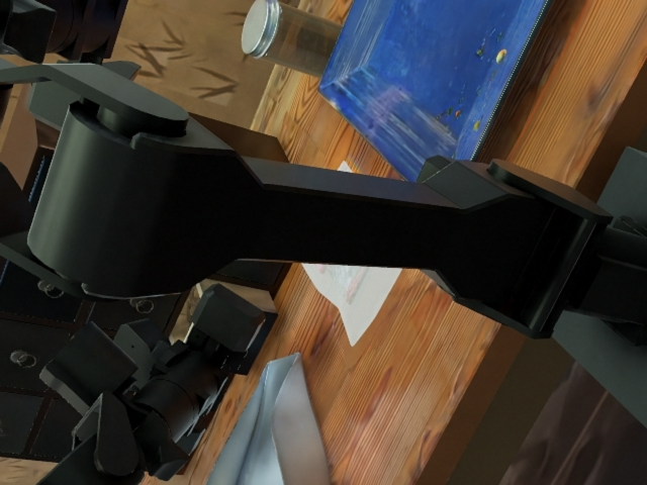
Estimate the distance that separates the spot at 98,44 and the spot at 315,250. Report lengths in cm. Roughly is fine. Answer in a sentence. It comes to 32 cm.
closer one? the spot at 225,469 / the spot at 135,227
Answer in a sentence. I'd say the spot at 135,227.
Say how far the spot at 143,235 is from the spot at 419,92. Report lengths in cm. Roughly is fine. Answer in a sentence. It comes to 54 cm.
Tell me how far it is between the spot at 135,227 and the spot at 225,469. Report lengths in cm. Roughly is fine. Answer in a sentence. The distance is about 71 cm.
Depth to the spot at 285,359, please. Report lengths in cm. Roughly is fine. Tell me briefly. 102 cm from the camera.
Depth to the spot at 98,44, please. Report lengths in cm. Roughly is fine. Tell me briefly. Maybe 70 cm.
